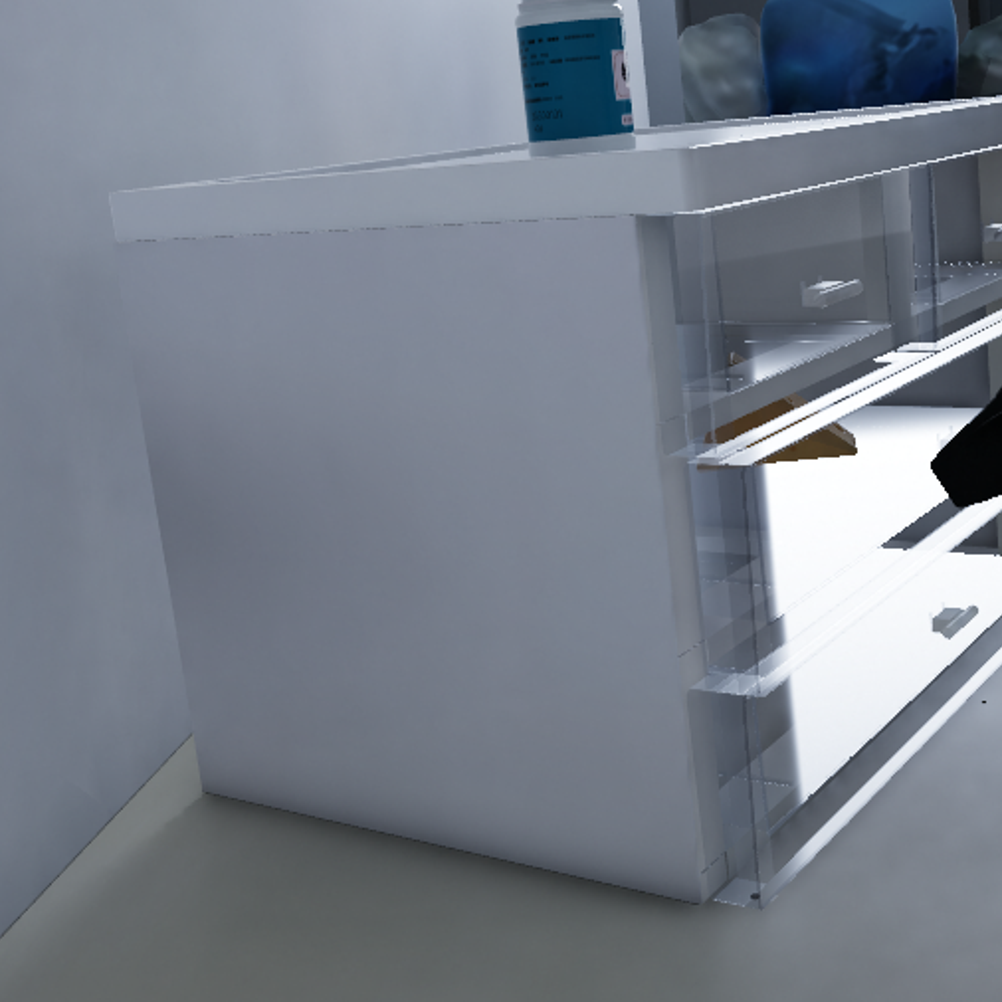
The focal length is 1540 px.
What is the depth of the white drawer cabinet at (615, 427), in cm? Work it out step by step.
Real size ≈ 23.4 cm
Edge pixels: (587, 152), (663, 896)
Size in pixels = sqrt((663 - 587)^2 + (896 - 152)^2) = 748 px
Depth = focal length * real size / size in pixels = 1540 * 23.4 / 748 = 48.2 cm
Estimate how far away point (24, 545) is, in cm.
54.3
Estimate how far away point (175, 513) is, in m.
0.578
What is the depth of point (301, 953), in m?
0.480
